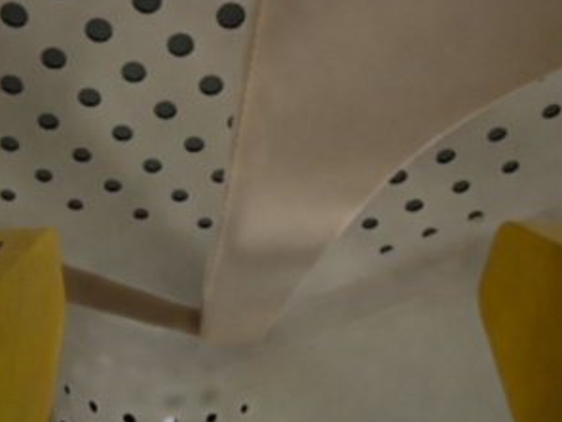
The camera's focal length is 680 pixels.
real distance the point at (139, 213) to the point at (540, 12): 16 centimeters
depth gap the point at (90, 145) vs the point at (540, 12): 13 centimeters
dist the point at (542, 333) to the point at (369, 238): 14 centimeters
the point at (82, 147) distance from lens: 18 centimeters
